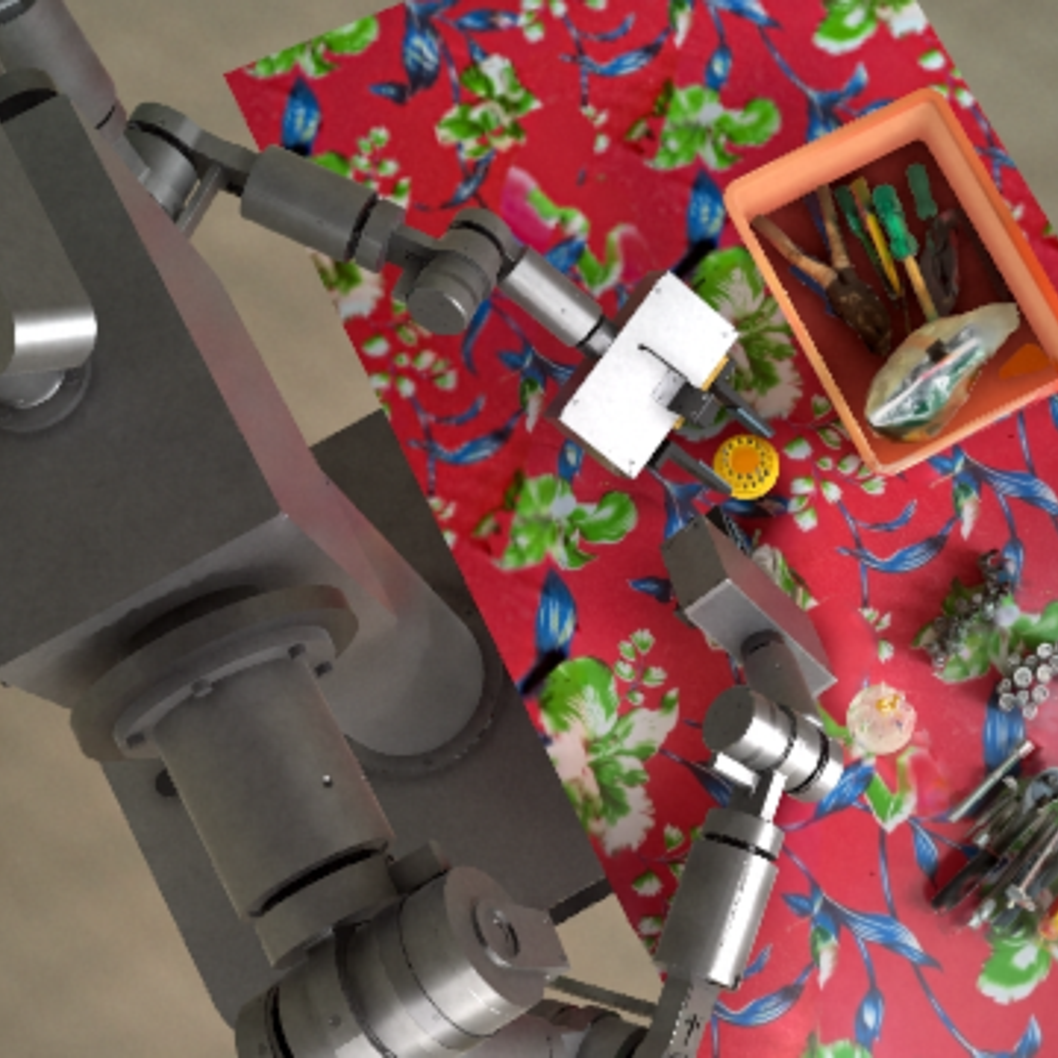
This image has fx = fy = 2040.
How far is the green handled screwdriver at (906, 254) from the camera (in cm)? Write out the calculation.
Physical size: about 12.9 cm
Edges: (879, 185), (932, 319)
Apparent size = sqrt((932 - 879)^2 + (319 - 185)^2) = 144 px
Depth = focal length * physical size / apparent size = 2040 * 12.9 / 144 = 182.8 cm
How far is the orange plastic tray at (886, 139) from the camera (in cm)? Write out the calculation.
Physical size: about 28.0 cm
Edges: (829, 135), (987, 425)
Apparent size = sqrt((987 - 829)^2 + (425 - 135)^2) = 330 px
Depth = focal length * physical size / apparent size = 2040 * 28.0 / 330 = 173.1 cm
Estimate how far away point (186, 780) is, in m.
1.098
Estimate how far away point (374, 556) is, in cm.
155.9
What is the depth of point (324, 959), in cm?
106.8
